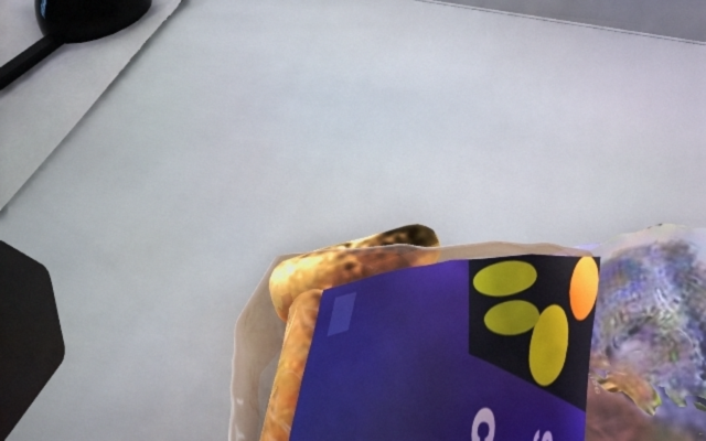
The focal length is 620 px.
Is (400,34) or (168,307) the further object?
(400,34)

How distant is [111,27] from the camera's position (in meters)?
0.238

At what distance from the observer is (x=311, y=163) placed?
194mm

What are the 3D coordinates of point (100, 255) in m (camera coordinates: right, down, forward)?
(-0.068, 0.009, 0.169)

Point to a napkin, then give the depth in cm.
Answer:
(30,137), 19.9 cm

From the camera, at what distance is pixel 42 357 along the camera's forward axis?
6.6 cm

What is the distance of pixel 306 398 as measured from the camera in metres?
0.104

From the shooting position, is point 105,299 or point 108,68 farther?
point 108,68

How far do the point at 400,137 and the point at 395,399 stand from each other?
12.1cm

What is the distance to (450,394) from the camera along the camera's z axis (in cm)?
9.3

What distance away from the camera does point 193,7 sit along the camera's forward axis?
0.851ft

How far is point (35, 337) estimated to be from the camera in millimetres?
65

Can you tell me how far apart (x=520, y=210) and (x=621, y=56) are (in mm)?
96

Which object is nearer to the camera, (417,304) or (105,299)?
(417,304)

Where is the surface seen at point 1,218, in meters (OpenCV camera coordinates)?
(-0.100, 0.000, 0.178)

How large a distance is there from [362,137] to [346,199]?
0.094 feet

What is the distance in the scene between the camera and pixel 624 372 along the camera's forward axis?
13.4 cm

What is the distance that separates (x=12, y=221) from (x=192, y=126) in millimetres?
61
